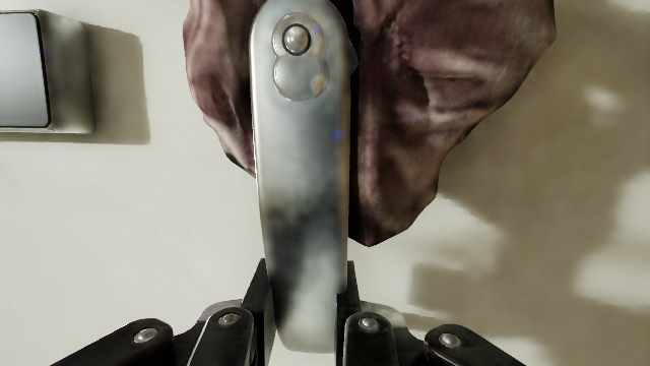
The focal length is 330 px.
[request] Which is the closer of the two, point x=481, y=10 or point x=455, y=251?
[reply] Point x=481, y=10.
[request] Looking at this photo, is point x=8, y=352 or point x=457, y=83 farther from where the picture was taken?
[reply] Point x=8, y=352.
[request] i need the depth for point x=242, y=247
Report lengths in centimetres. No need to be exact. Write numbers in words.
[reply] Seventeen centimetres.
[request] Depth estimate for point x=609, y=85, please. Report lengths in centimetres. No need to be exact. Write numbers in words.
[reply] Fourteen centimetres.
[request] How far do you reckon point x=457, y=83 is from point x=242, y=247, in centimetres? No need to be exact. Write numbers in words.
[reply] Thirteen centimetres.
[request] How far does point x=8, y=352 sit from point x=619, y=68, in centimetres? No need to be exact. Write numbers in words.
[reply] Thirty-four centimetres.
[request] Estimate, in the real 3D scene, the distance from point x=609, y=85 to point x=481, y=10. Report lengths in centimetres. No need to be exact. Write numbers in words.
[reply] Ten centimetres.
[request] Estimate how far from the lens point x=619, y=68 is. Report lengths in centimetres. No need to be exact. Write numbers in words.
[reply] Fourteen centimetres.
